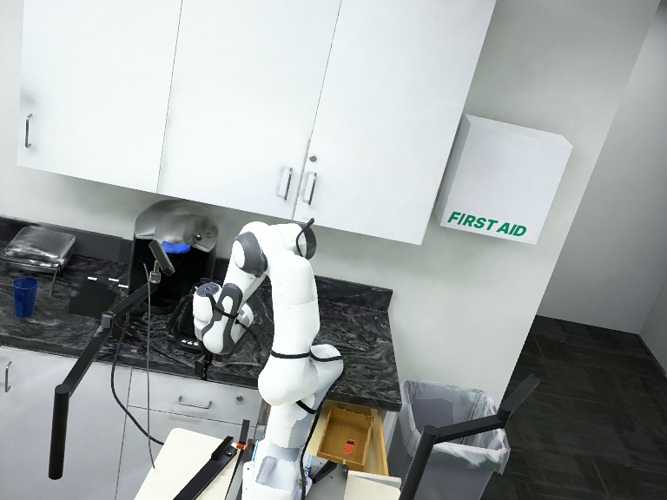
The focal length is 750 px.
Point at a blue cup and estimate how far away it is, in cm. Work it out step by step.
Location: (22, 284)
Edge pixels: (25, 277), (25, 317)
Size in pixels = 317 - 277 = 40 px
Actual size ~ 13.5 cm
Depth = focal length * actual size / size in pixels = 750 * 13.5 / 40 = 253.1 cm
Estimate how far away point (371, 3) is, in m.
2.257
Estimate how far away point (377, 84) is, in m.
2.366
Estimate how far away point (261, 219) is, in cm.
291.1
